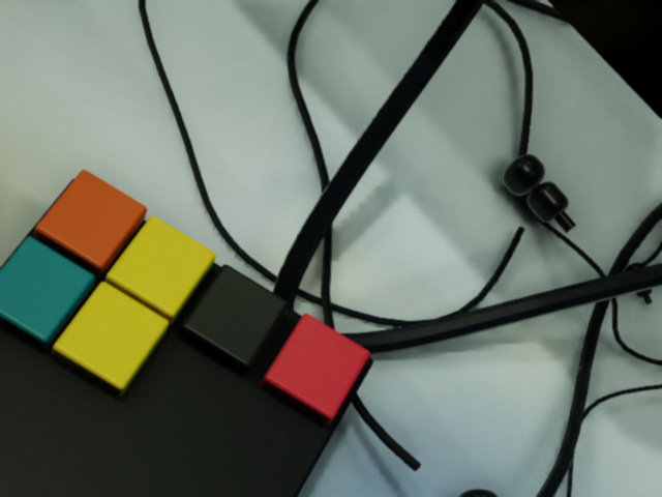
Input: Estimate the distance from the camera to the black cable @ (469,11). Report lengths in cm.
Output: About 31.3 cm.
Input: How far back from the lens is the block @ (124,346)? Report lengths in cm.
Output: About 28.6 cm.
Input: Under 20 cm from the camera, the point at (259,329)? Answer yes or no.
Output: No.
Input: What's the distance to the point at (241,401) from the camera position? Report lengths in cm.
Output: About 29.3 cm.
